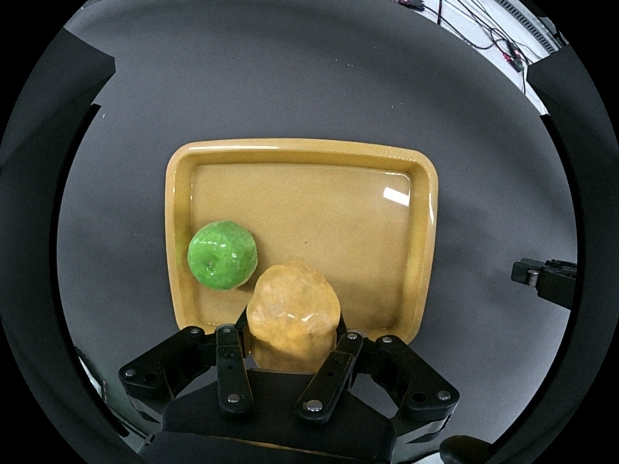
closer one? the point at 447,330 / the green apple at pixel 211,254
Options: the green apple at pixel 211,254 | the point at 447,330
the green apple at pixel 211,254

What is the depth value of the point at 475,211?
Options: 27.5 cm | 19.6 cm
27.5 cm

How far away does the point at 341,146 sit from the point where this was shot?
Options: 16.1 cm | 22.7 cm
22.7 cm

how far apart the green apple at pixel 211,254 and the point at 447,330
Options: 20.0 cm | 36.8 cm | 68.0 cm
36.8 cm

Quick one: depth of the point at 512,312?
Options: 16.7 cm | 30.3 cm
30.3 cm

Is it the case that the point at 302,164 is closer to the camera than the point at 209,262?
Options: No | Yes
No

